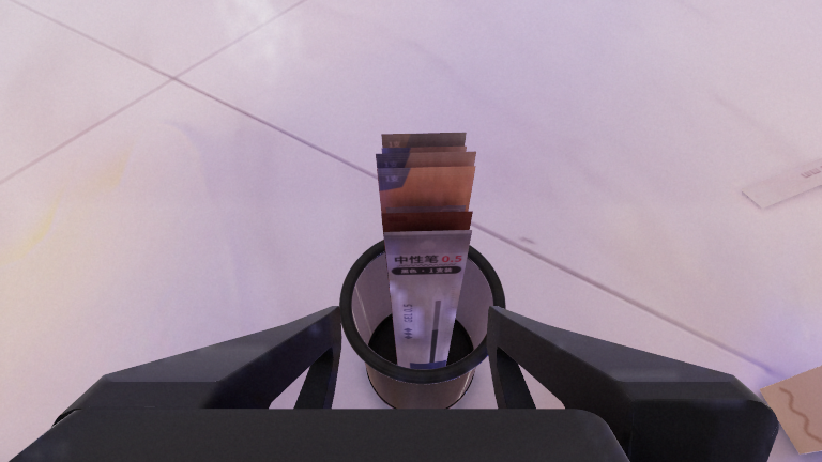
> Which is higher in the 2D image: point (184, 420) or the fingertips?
In the 2D image, the fingertips appear higher than point (184, 420).
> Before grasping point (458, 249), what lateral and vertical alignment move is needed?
Needs 1.7cm to the right and 1.5cm up to point at point (458, 249).
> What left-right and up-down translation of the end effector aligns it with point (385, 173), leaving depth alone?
1.0cm to the left and 4.3cm up, roughly.
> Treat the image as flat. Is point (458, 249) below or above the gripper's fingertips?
Point (458, 249) appears above the gripper's fingertips in the image.
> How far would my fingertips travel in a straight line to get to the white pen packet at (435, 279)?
It's 4.2cm.
